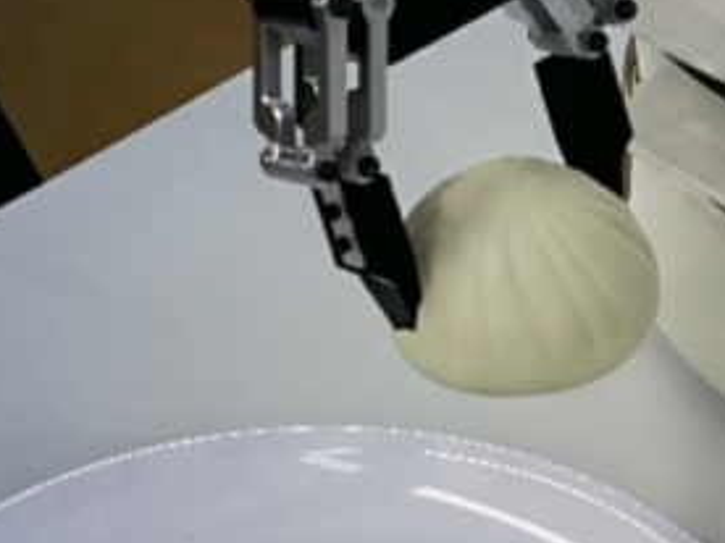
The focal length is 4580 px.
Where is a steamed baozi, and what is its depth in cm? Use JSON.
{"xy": [516, 247], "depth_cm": 125.8}
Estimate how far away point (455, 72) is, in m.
1.68
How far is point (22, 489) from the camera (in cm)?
150.1
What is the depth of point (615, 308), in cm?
126.7
